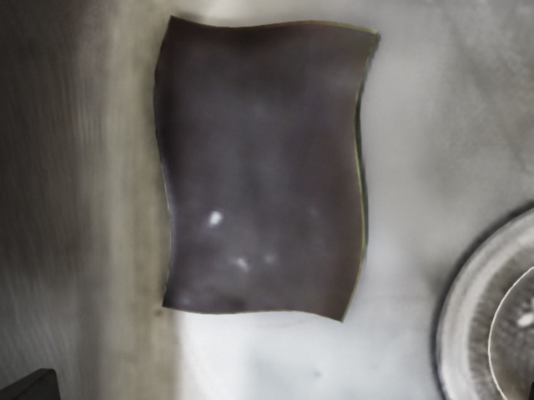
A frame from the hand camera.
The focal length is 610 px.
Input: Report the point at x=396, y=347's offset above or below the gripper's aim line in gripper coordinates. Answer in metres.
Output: Shift 0.07 m down.
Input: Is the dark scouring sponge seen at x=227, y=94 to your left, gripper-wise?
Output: yes
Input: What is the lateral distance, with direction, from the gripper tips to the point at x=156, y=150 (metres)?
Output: About 0.05 m left.
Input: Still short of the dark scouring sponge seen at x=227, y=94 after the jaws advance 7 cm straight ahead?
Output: yes
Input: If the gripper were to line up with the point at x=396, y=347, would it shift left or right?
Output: For the point at x=396, y=347, it's right.
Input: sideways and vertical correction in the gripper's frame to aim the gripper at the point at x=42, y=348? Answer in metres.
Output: Move 0.08 m left and 0.04 m down.
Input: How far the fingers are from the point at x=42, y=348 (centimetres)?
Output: 11 cm, roughly.
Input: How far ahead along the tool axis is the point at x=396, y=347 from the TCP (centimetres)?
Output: 11 cm from the fingertips.
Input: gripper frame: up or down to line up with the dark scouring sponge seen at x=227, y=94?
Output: Move the gripper up.
